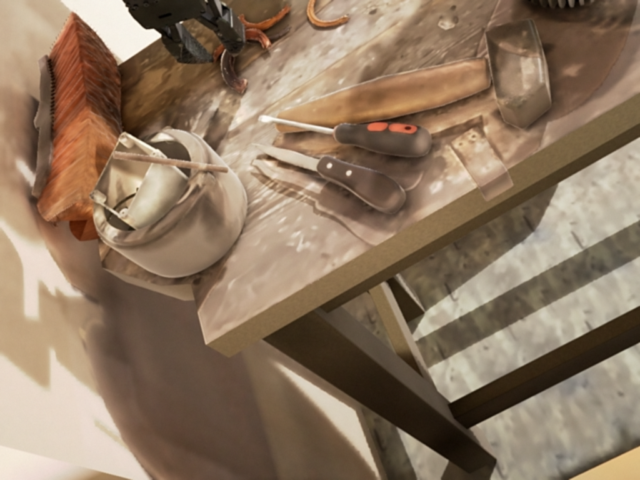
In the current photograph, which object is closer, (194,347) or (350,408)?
(194,347)

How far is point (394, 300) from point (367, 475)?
0.372 m

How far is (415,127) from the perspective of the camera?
68.7 centimetres

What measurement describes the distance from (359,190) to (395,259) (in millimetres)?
83

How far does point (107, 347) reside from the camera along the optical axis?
830 mm

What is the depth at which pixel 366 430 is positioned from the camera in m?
1.613

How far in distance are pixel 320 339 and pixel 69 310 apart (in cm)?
29.6

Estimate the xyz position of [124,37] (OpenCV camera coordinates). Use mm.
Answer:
(-439, -455, 1544)

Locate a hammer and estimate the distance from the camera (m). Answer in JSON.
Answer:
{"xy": [417, 88], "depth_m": 0.710}

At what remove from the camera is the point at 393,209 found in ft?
2.205

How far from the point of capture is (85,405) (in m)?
0.733

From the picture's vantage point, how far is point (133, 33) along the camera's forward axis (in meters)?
1.623

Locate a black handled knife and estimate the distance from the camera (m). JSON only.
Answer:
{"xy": [380, 185], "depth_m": 0.675}

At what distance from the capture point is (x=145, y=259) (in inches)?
28.64

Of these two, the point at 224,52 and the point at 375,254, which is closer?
the point at 375,254

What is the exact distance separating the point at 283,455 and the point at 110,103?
0.612 m

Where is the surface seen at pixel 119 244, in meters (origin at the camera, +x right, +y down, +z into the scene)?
(-0.209, 0.004, 0.715)

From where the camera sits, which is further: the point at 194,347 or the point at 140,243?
the point at 194,347

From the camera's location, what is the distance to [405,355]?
134.7cm
